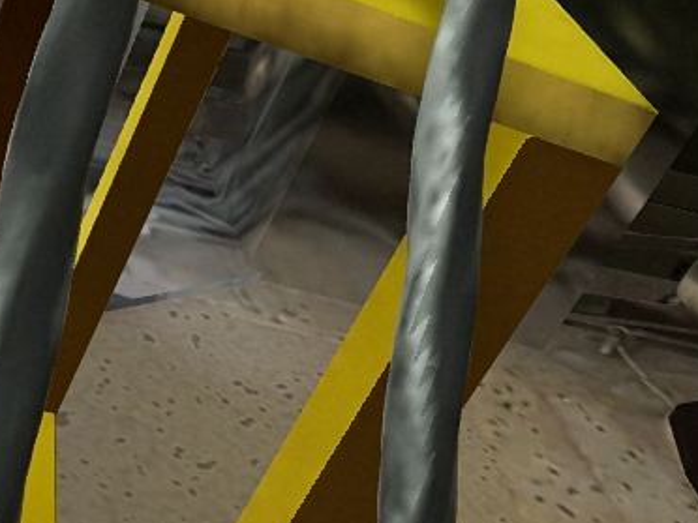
Operator: Relative to the spot at pixel [34, 297], how far back does the spot at pixel [419, 364] sit?
(a) 3cm
(b) 2cm
Robot: (a) 3cm
Operator: How far away from the viewer does the long grey rod located at [432, 224] sit?
(a) 21cm
(b) 12cm
(c) 7cm
(d) 4cm
Robot: (a) 21cm
Operator: depth from camera for the spot at pixel [455, 250]
(a) 21cm
(b) 5cm
(c) 10cm
Robot: (a) 21cm
